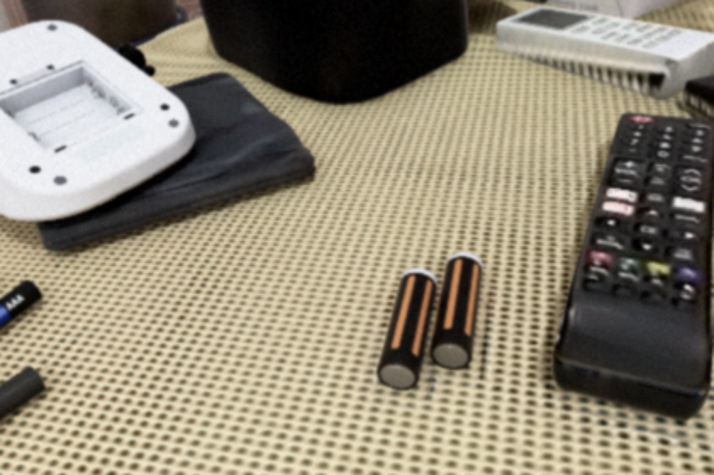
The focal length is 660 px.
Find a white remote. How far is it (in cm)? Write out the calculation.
Position in the image: (645, 44)
Edges: (495, 34), (712, 70)
Size in the image = sqrt((712 - 495)^2 + (70 - 34)^2) = 220 px
Actual size: about 12.9 cm
Depth = focal length * actual size / size in the image = 660 * 12.9 / 220 = 38.7 cm
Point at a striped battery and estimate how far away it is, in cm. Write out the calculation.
Position in the image: (446, 326)
Edges: (437, 308), (478, 313)
Size in the image = sqrt((478 - 437)^2 + (313 - 308)^2) = 41 px
Actual size: about 1.4 cm
Depth = focal length * actual size / size in the image = 660 * 1.4 / 41 = 22.5 cm
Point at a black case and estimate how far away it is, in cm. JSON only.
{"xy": [353, 16], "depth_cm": 37.0}
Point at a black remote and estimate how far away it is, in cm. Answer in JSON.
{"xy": [670, 257], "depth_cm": 22.1}
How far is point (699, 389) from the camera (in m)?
0.189
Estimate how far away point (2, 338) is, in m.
0.266
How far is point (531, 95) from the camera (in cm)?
38.9
